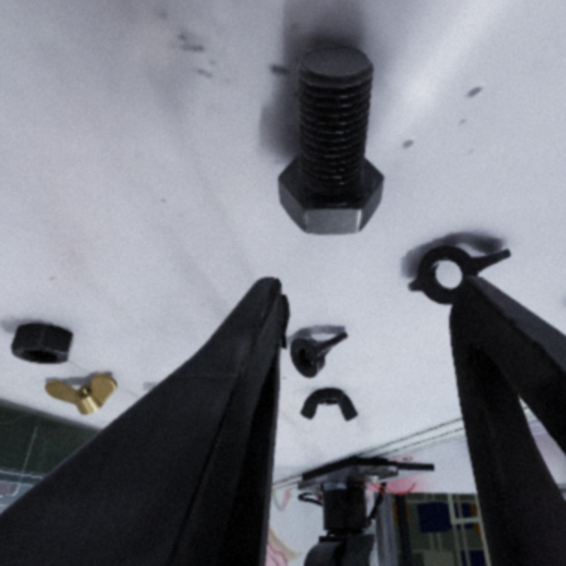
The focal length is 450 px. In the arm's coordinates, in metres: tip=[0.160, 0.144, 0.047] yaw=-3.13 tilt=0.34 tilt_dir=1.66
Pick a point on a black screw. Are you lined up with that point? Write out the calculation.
Black screw: pixel (342, 171)
Where the gripper would land: (360, 225)
Offset right in the image ≈ -0.005 m
Offset up in the image ≈ 0.012 m
Image right, in the arm's axes = (cos(yaw), sin(yaw)) = (cos(-3.13), sin(-3.13)) = (-1.000, -0.012)
Image up, in the arm's axes = (-sin(yaw), cos(yaw)) = (0.012, -1.000)
Move = offset right × image right + offset up × image up = -0.005 × (-1.000, -0.012) + 0.012 × (0.012, -1.000) = (0.005, -0.012) m
Goal = tip + move = (0.160, 0.144) + (0.005, -0.012) = (0.165, 0.132) m
Distance to move = √(0.005² + (-0.012)²) = 0.013 m
Lined up (within 0.02 m)? 0.013 < 0.02, so yes
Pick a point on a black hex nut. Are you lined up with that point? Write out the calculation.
Black hex nut: pixel (45, 346)
Where the gripper would land: (360, 225)
Offset right in the image ≈ -0.135 m
Offset up in the image ≈ -0.104 m
Image right, in the arm's axes = (cos(yaw), sin(yaw)) = (cos(-3.13), sin(-3.13)) = (-1.000, -0.012)
Image up, in the arm's axes = (-sin(yaw), cos(yaw)) = (0.012, -1.000)
Move = offset right × image right + offset up × image up = -0.135 × (-1.000, -0.012) + (-0.104) × (0.012, -1.000) = (0.134, 0.106) m
Goal = tip + move = (0.160, 0.144) + (0.134, 0.106) = (0.294, 0.250) m
Distance to move = √(0.134² + 0.106²) = 0.171 m
Lined up (within 0.02 m)? 0.171 ≥ 0.02, so no
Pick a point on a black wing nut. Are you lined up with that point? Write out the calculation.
Black wing nut: pixel (446, 297)
Where the gripper would land: (360, 225)
Offset right in the image ≈ 0.035 m
Offset up in the image ≈ -0.051 m
Image right, in the arm's axes = (cos(yaw), sin(yaw)) = (cos(-3.13), sin(-3.13)) = (-1.000, -0.012)
Image up, in the arm's axes = (-sin(yaw), cos(yaw)) = (0.012, -1.000)
Move = offset right × image right + offset up × image up = 0.035 × (-1.000, -0.012) + (-0.051) × (0.012, -1.000) = (-0.036, 0.051) m
Goal = tip + move = (0.160, 0.144) + (-0.036, 0.051) = (0.124, 0.195) m
Distance to move = √((-0.036)² + 0.051²) = 0.062 m
Lined up (within 0.02 m)? 0.062 ≥ 0.02, so no
